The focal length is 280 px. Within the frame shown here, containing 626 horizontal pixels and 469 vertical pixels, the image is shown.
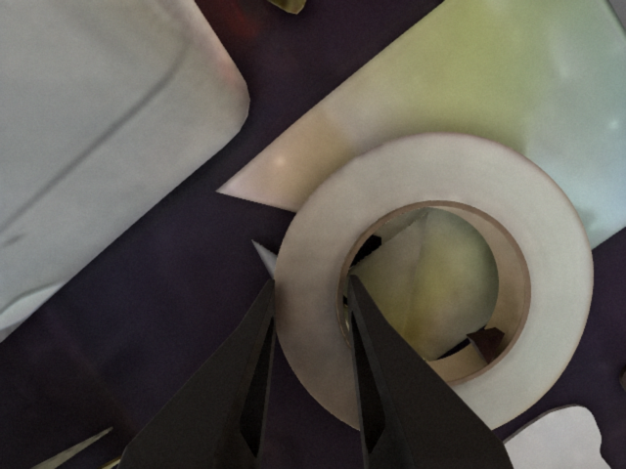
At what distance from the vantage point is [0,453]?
17.7cm

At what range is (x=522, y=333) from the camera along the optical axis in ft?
0.413

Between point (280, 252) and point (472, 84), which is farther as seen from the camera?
point (472, 84)

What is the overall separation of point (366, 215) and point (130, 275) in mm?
136

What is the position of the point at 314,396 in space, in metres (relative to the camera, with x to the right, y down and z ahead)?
(0.001, 0.074, 0.130)

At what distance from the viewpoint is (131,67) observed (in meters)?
0.065

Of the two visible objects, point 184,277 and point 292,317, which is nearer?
point 292,317

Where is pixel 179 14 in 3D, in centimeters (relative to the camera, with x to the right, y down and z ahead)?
(-3.3, -5.5, 7.0)

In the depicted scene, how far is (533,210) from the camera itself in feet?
0.397

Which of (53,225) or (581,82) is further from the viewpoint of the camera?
(581,82)

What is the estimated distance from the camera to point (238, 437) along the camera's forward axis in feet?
0.239

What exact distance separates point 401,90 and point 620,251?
0.151 meters

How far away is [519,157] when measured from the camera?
0.390 ft

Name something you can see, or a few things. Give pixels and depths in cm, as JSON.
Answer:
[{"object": "white tape roll", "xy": [435, 171], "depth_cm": 11.9}]

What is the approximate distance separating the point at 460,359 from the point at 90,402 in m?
0.214

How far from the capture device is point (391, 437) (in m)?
0.067

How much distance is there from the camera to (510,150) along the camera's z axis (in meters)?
0.119

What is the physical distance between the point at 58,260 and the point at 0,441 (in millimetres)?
151
